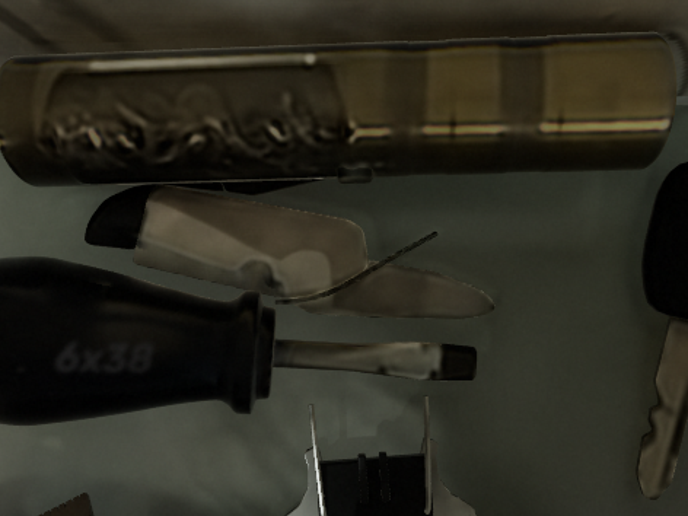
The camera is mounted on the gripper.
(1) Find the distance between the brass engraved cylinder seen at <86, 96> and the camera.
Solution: 9.7 centimeters
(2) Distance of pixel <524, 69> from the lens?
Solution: 9.3 centimeters
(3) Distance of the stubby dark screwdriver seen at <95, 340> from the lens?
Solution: 9.1 centimeters
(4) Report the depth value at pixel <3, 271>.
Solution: 9.4 centimeters
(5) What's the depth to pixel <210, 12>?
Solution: 9.7 centimeters
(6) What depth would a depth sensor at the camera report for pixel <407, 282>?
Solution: 11.3 centimeters
